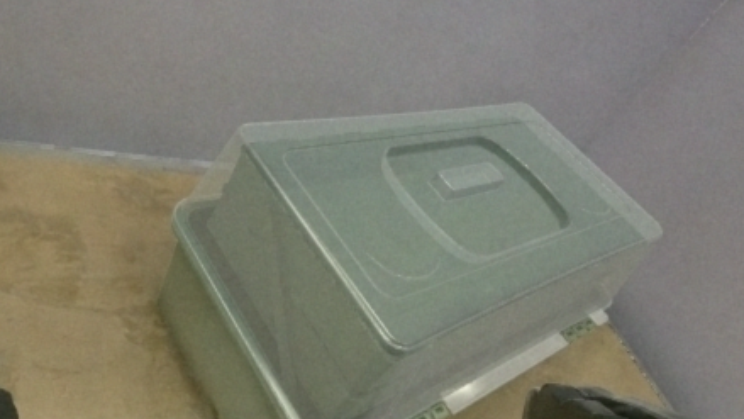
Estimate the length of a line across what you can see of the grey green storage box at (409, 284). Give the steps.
Real size ≈ 24.8 cm
Endpoints: (309, 118), (479, 398)
Size in pixels = √((479 − 309)² + (398 − 118)²) = 328 px
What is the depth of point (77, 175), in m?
0.618
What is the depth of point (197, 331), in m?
0.489
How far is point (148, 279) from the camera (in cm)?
56.3
